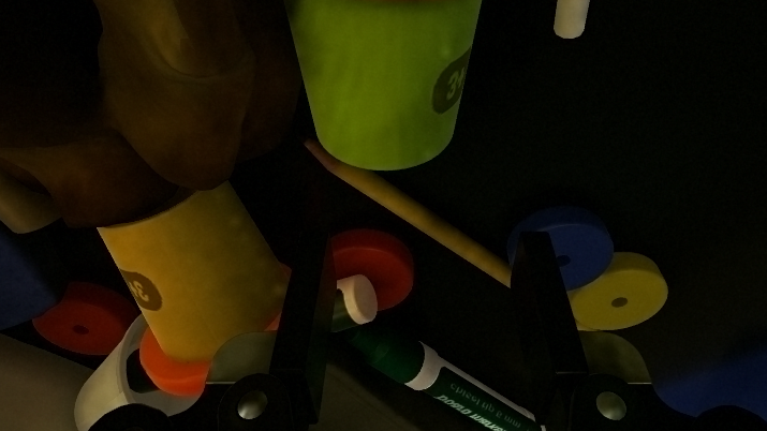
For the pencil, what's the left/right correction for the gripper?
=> right by 2.6cm
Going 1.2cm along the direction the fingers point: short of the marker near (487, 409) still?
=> yes
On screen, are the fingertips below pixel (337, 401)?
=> no
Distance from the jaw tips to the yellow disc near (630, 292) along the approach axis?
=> around 3.1cm
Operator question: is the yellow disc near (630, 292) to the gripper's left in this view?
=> no
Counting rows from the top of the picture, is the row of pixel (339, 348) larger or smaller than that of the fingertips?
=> larger
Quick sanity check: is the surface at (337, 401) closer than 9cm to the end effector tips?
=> no
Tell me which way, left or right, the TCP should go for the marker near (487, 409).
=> right
